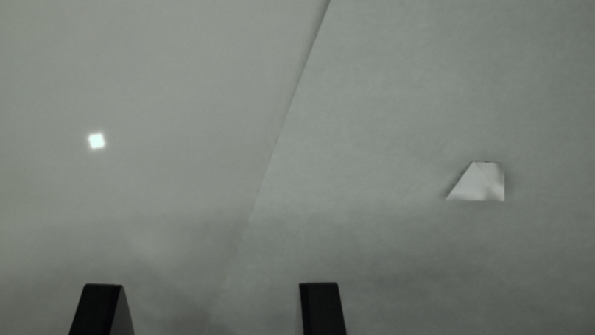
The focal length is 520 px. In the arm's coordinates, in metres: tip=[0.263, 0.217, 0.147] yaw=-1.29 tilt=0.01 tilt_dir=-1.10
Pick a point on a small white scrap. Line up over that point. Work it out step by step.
Small white scrap: pixel (481, 176)
Where the gripper would land: (223, 153)
Offset right in the image ~ 0.071 m
Offset up in the image ~ -0.005 m
Image right, in the arm's axes = (cos(yaw), sin(yaw)) = (cos(-1.29), sin(-1.29)) = (0.277, -0.961)
Image up, in the arm's axes = (-sin(yaw), cos(yaw)) = (0.961, 0.277)
Move = offset right * image right + offset up * image up = 0.071 * (0.277, -0.961) + (-0.005) * (0.961, 0.277) = (0.015, -0.070) m
Target = tip + move = (0.263, 0.217) + (0.015, -0.070) = (0.278, 0.147) m
Length of the move = sqrt(0.015**2 + (-0.070)**2) = 0.072 m
Already lined up (within 0.02 m)? 0.072 >= 0.02, so no
